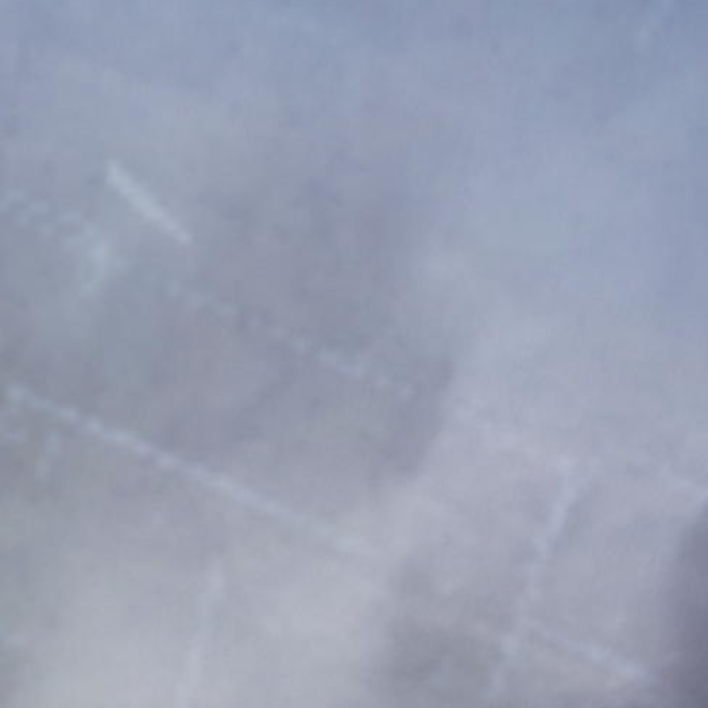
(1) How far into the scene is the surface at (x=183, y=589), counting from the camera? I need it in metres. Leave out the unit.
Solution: 0.202
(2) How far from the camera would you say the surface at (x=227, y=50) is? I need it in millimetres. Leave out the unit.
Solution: 152
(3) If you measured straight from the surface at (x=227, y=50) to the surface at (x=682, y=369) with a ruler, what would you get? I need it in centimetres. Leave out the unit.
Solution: 9.4
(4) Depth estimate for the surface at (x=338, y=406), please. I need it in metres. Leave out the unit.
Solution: 0.181
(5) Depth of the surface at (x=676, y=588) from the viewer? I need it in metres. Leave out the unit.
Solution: 0.198
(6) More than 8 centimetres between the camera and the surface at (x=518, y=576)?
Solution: yes
